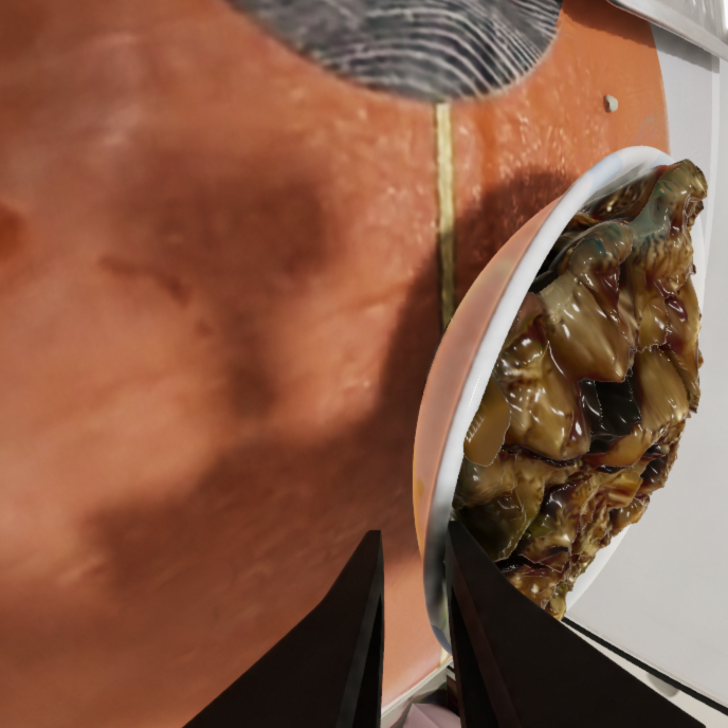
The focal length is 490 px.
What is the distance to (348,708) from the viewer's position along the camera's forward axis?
0.05m

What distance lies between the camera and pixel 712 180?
1.061ft

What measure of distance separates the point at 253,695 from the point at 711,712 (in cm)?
157.6

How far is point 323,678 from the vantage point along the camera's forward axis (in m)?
0.05

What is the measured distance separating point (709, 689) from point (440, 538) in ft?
3.43

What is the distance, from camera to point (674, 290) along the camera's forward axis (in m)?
0.10

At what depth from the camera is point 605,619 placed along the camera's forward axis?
2.723ft

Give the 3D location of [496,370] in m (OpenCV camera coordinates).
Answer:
(0.026, 0.001, 0.094)

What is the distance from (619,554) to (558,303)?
86.1 centimetres

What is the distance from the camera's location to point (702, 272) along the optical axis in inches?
6.66

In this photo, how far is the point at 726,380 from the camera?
0.52 meters

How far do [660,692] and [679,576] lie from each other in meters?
0.77

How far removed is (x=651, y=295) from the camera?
103mm

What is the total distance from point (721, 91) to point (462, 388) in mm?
591

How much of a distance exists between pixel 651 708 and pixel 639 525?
0.83 metres

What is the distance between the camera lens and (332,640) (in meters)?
0.06

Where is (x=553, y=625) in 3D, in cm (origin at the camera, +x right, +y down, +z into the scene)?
(2.5, 3.6, 5.7)

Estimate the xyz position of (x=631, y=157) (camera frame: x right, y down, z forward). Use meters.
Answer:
(0.064, -0.052, 0.101)
